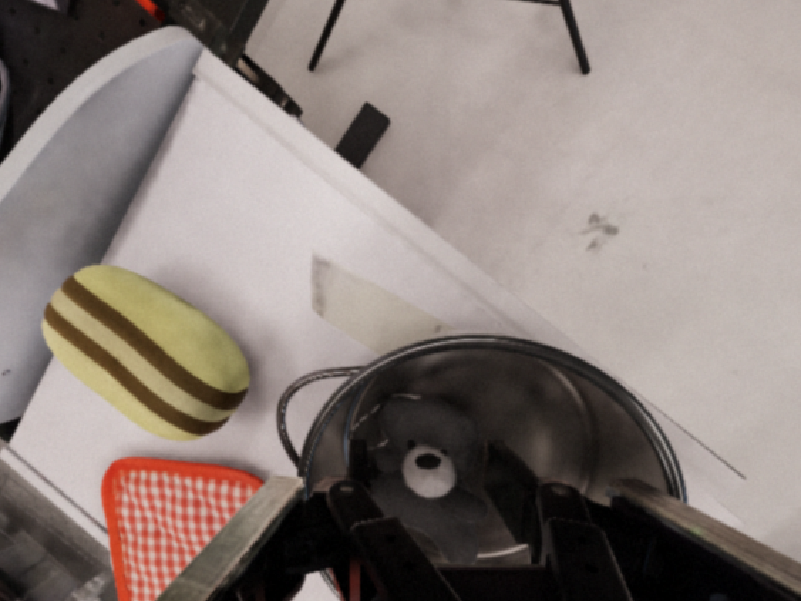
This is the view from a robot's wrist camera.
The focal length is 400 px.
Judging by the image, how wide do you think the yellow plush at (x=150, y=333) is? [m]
roughly 0.051 meters
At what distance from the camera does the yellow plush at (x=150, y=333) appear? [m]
roughly 0.156 meters
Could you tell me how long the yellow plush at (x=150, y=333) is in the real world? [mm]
roughly 82 millimeters
